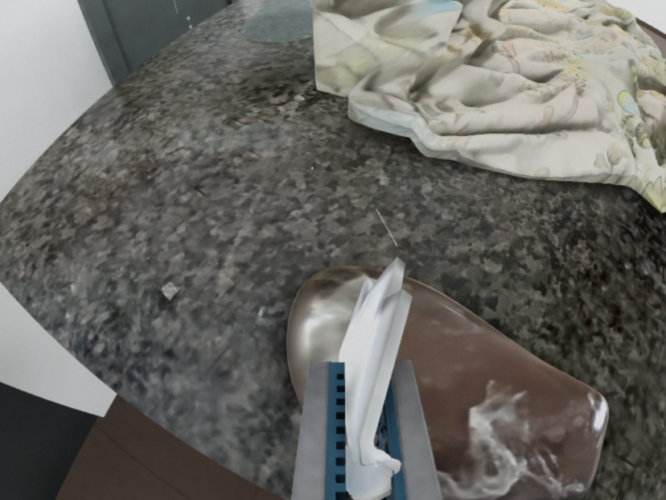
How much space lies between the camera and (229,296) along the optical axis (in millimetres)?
260

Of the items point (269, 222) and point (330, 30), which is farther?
point (330, 30)

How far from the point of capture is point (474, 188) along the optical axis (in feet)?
1.021

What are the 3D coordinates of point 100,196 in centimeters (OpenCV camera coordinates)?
(-23.4, -5.5, 32.0)

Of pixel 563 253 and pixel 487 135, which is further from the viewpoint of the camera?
pixel 487 135

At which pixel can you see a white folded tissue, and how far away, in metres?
[371,352], 0.081 metres

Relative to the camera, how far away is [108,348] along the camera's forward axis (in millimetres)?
238

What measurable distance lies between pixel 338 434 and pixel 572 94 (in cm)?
41.6

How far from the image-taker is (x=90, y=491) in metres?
0.756

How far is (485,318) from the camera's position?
0.807 ft

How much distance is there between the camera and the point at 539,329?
23.9cm

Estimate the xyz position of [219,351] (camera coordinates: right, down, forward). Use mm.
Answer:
(-77, 69, 238)

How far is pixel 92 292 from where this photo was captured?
10.34 inches

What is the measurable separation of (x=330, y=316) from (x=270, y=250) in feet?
0.278

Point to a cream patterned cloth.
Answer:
(473,91)

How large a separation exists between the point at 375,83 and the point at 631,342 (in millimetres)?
334

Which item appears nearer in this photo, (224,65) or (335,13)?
(335,13)

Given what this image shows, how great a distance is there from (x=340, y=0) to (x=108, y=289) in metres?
0.344

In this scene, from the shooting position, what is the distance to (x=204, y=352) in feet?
0.780
